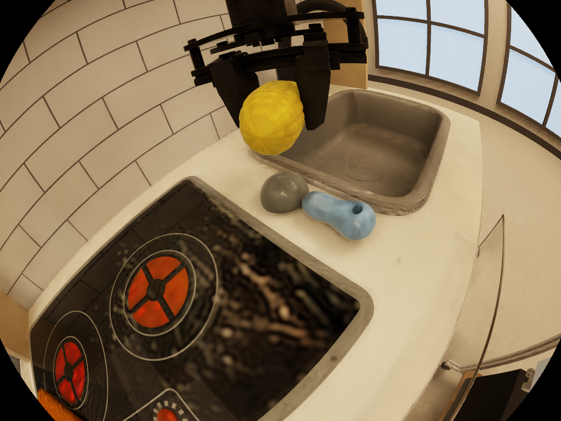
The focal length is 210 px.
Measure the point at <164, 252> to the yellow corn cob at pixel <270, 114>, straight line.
about 113 mm
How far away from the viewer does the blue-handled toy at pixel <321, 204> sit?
about 121 mm
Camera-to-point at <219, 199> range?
about 156 mm
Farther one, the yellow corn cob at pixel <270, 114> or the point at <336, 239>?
the point at <336, 239>
